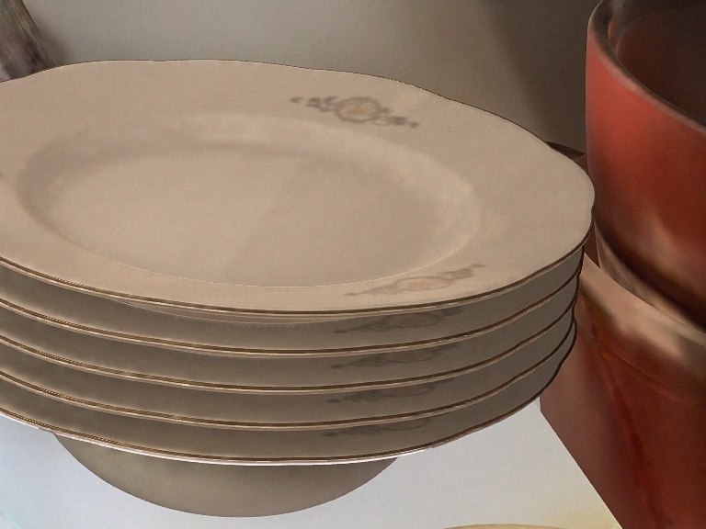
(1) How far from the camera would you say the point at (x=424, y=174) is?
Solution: About 47.8 centimeters
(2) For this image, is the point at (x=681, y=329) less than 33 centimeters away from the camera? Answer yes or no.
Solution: No
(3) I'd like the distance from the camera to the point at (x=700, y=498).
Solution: About 43.2 centimeters
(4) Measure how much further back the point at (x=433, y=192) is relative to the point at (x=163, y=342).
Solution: About 10.6 centimeters
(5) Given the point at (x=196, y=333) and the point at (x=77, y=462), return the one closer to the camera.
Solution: The point at (x=196, y=333)
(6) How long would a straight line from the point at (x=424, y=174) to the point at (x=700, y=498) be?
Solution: About 11.8 centimeters
